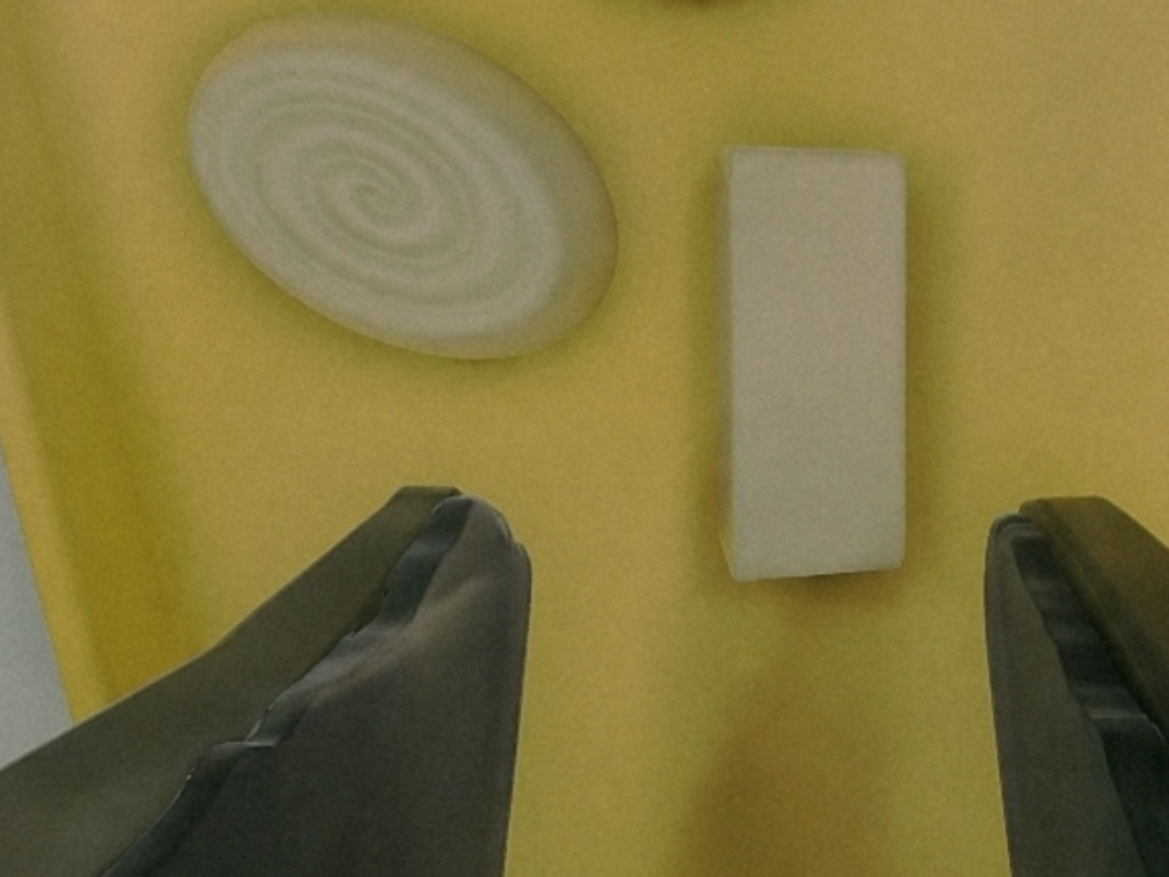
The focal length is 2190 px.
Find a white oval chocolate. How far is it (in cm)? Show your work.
Position in the image: (364, 119)
Opposite edges: (199, 81), (608, 286)
Size in the image = √((608 − 199)² + (286 − 81)²) = 457 px
Physical size ≈ 3.9 cm
Depth = focal length × physical size ÷ size in the image = 2190 × 3.9 ÷ 457 = 18.7 cm
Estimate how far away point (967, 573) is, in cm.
20.2
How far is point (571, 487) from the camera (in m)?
0.20
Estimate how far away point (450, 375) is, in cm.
20.0
